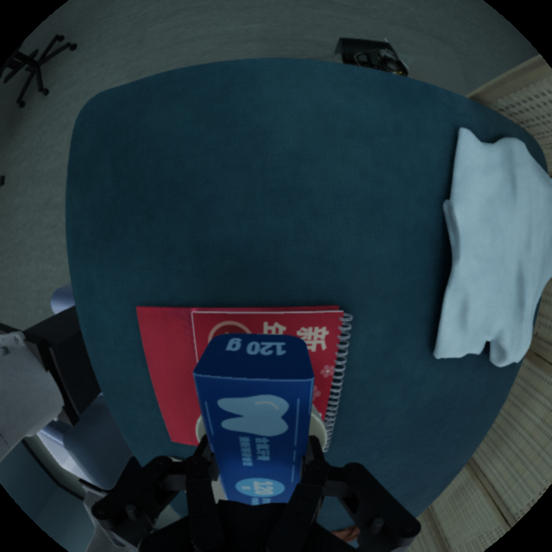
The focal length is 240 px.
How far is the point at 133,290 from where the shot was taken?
21.7 cm

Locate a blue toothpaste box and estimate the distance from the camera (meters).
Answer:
(241, 391), 0.098 meters

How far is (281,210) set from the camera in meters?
0.20

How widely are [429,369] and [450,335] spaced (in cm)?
6.6

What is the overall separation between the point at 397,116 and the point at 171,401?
404 millimetres

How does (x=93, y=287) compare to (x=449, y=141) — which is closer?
(x=449, y=141)

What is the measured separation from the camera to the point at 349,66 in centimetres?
16.8

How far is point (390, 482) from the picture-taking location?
0.979ft

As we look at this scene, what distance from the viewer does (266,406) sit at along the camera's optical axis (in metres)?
0.10

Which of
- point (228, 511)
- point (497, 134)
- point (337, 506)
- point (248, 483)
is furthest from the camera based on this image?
point (337, 506)

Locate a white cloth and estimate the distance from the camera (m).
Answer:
(500, 266), 0.186 m

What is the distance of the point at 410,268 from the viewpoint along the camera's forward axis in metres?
0.21

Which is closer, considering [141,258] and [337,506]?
[141,258]

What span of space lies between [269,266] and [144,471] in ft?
0.60

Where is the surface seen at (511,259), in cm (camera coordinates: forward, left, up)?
(17.9, -27.4, 2.0)

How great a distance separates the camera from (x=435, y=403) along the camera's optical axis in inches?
9.91

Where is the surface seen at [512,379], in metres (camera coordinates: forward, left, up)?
(0.253, -0.439, -0.191)

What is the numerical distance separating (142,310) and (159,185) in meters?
0.13

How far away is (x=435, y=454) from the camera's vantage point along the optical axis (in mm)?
284
